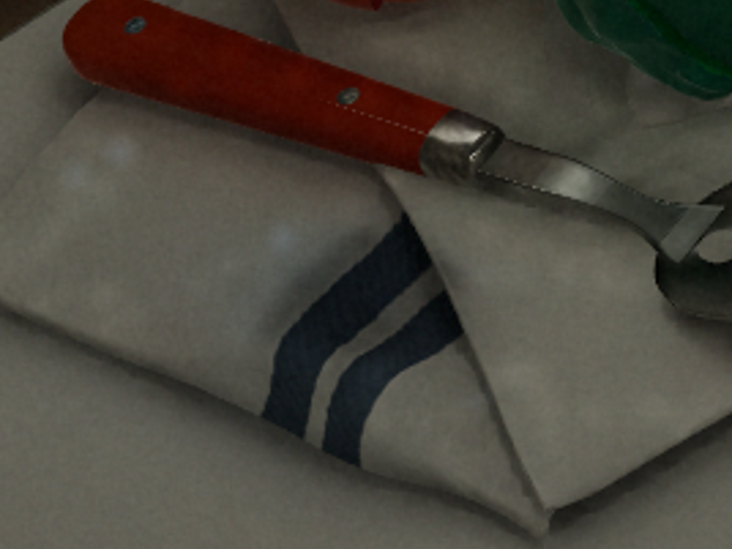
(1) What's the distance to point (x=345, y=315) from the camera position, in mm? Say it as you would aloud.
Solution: nine hundred forty millimetres
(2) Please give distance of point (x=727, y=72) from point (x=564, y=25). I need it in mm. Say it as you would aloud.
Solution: forty-three millimetres
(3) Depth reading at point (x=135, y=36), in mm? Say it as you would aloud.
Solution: one thousand five millimetres
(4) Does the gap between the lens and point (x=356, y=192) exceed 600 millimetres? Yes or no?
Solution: yes
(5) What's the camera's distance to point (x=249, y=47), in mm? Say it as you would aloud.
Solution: nine hundred ninety-four millimetres
